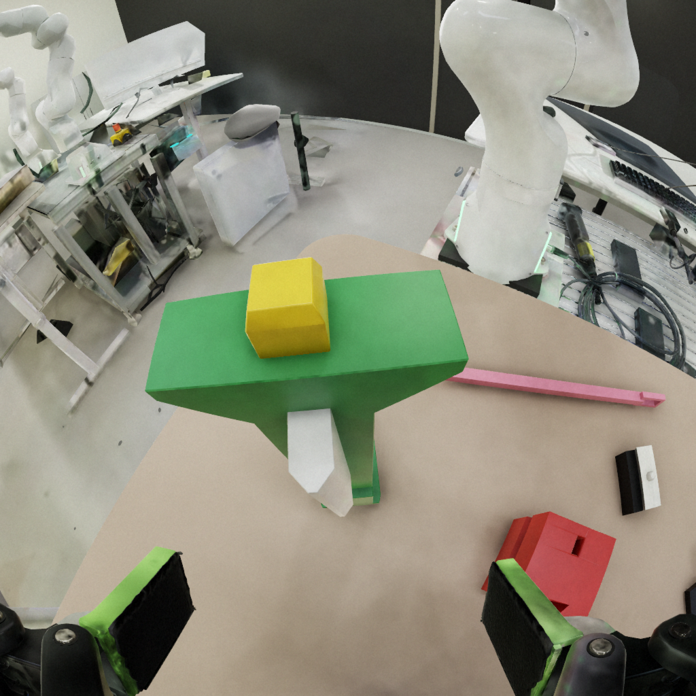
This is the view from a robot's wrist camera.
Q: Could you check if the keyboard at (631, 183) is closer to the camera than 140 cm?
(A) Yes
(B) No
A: (A) Yes
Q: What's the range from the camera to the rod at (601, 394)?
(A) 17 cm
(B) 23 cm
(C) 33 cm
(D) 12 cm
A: (B) 23 cm
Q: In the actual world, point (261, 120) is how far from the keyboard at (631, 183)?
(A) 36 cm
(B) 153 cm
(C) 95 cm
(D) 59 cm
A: (B) 153 cm
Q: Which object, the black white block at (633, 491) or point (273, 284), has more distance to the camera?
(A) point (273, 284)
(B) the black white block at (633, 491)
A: (B) the black white block at (633, 491)
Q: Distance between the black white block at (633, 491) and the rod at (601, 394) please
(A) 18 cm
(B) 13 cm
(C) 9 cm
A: (C) 9 cm
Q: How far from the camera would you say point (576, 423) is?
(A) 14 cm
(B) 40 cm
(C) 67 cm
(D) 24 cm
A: (D) 24 cm
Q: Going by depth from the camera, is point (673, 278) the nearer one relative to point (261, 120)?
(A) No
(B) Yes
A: (B) Yes
